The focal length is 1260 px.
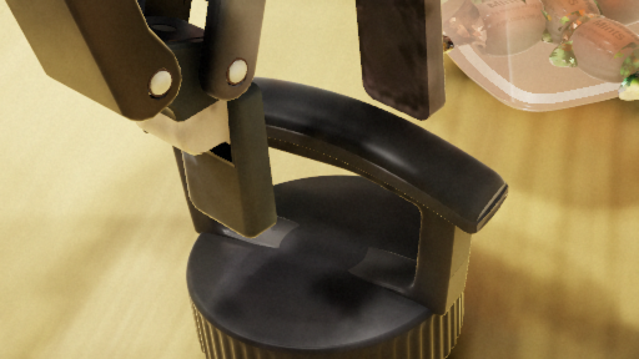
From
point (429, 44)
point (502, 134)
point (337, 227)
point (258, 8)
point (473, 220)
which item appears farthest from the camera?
point (502, 134)

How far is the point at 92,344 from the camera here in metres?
0.321

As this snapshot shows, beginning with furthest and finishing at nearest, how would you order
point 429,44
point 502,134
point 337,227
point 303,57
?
point 303,57
point 502,134
point 337,227
point 429,44

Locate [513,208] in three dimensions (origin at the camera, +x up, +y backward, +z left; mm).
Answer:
(-8, -351, -54)

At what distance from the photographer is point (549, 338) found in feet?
1.014

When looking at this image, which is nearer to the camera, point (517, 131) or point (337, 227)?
point (337, 227)

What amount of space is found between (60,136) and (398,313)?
156mm

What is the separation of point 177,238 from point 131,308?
3.0 cm

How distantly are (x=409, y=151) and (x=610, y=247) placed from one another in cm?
9.0

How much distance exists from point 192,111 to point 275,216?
0.037 metres

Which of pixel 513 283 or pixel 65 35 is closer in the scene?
pixel 65 35

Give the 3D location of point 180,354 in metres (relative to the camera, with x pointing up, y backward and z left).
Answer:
(-0.044, -0.315, 0.035)

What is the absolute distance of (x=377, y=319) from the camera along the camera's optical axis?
0.945ft

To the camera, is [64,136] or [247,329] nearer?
[247,329]

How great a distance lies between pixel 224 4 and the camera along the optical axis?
9.15 inches

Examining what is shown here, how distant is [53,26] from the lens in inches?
8.64

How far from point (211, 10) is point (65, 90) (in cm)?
19.9

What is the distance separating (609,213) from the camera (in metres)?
0.346

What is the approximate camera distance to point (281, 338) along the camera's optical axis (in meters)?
0.286

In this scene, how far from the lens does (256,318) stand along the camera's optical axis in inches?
11.49

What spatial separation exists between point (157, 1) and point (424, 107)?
7.7cm

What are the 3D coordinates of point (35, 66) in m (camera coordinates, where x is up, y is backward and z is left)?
(0.039, -0.436, 0.099)

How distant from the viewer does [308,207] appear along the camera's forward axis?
323 mm
